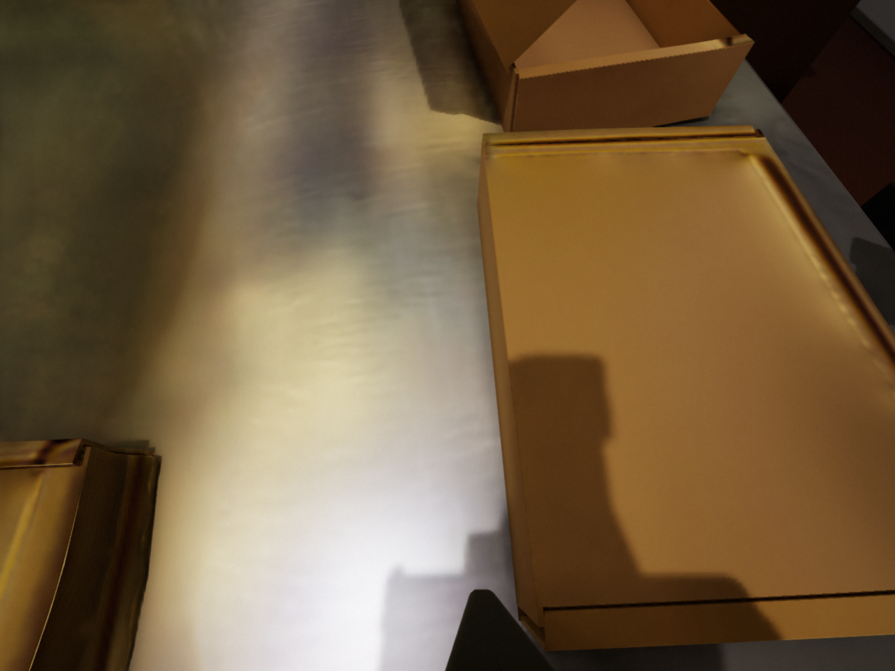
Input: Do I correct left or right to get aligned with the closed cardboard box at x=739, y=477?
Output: Right.
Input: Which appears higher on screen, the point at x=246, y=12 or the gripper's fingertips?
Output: The point at x=246, y=12.
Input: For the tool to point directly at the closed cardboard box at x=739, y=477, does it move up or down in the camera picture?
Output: Up.
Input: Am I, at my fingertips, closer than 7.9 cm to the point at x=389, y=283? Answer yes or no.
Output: No.
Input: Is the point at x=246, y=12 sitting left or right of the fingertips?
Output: Left.
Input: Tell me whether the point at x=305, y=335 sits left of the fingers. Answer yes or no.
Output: Yes.
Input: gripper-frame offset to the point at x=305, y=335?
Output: Left by 7.1 cm, up by 5.0 cm, forward by 10.0 cm.
